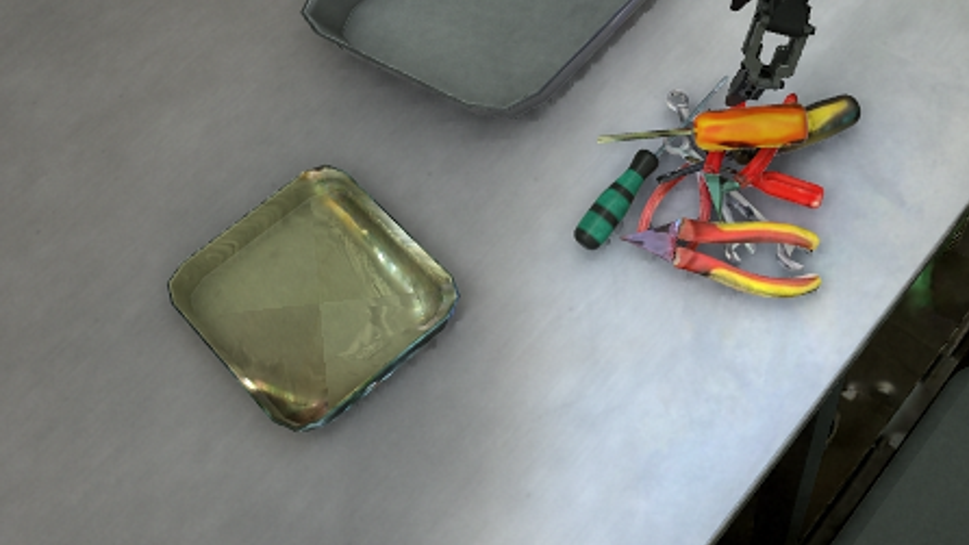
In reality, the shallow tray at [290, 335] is 176 mm wide.
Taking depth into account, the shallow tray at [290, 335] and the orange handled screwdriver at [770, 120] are 423 mm apart.
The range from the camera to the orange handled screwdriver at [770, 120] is 998 mm.
